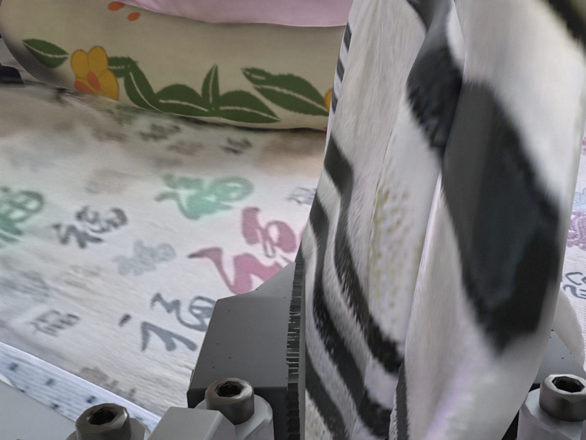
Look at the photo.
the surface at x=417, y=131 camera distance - 7.8 cm
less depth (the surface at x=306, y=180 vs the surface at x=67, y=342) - the surface at x=67, y=342
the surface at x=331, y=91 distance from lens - 103.8 cm
